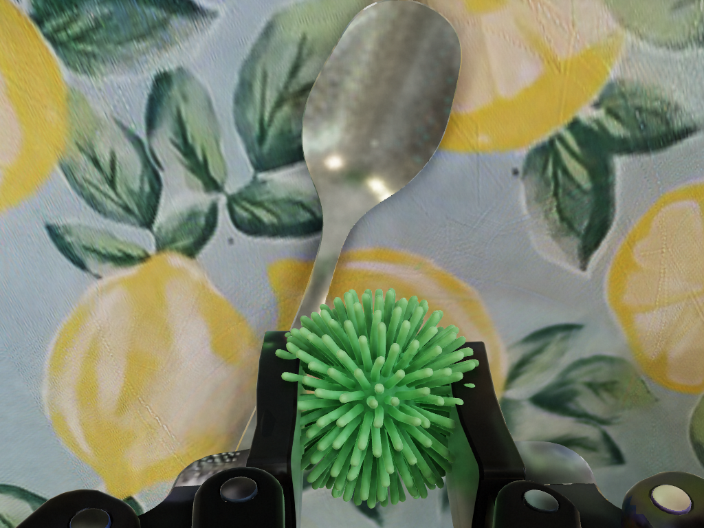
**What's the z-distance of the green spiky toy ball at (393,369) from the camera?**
0.14 metres from the camera.

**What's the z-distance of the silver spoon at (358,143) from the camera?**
0.23 metres from the camera.

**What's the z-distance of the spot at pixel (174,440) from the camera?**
0.27 metres from the camera.

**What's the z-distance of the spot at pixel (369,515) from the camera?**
0.29 metres from the camera.

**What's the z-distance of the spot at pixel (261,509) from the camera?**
0.11 metres from the camera.

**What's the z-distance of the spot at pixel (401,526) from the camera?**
0.29 metres from the camera.

